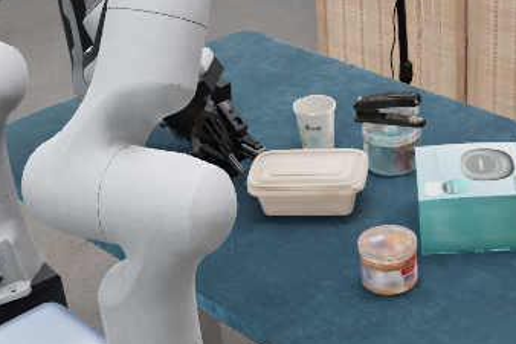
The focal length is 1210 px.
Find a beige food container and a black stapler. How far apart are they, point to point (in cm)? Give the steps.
Beige food container: at (284, 201), depth ≈ 190.7 cm
Black stapler: at (394, 112), depth ≈ 200.2 cm
Difference in the image plane ≈ 23.5 cm
Depth difference = 200.2 - 190.7 = 9.5 cm
Distance = √(difference in the image plane² + depth difference²) = √(23.5² + 9.5²) = 25.3 cm
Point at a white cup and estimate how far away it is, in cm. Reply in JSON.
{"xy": [313, 115], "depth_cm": 204.1}
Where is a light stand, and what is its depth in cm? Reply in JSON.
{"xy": [403, 71], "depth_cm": 270.7}
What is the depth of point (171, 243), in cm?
127.1
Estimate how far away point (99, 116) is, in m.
1.292
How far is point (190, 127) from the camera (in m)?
1.880
